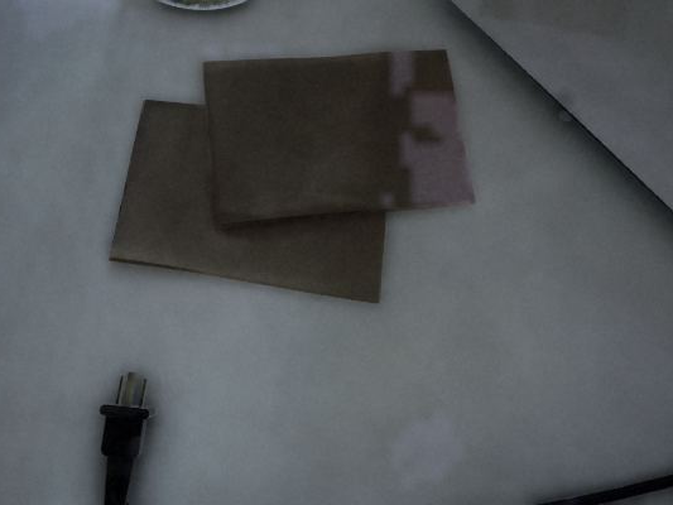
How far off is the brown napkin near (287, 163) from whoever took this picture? 396 millimetres
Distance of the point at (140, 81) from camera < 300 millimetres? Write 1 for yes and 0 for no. 0
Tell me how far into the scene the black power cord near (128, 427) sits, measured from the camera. 349 millimetres
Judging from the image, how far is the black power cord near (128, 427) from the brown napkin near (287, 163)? 181 millimetres
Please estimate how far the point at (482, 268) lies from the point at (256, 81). 189 millimetres
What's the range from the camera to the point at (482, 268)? 405 millimetres
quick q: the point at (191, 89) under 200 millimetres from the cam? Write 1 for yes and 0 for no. 0
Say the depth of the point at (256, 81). 404 millimetres
